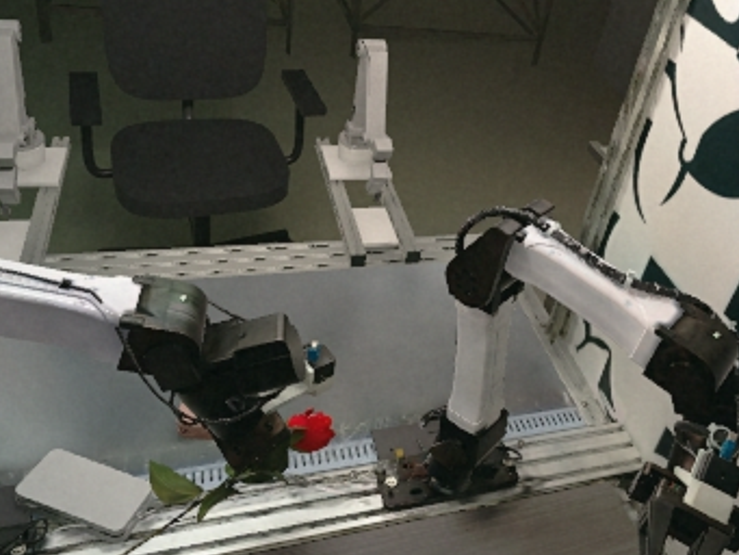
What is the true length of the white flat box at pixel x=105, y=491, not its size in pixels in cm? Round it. 15
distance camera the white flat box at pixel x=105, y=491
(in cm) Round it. 87
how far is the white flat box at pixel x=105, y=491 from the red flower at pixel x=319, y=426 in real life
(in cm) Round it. 29
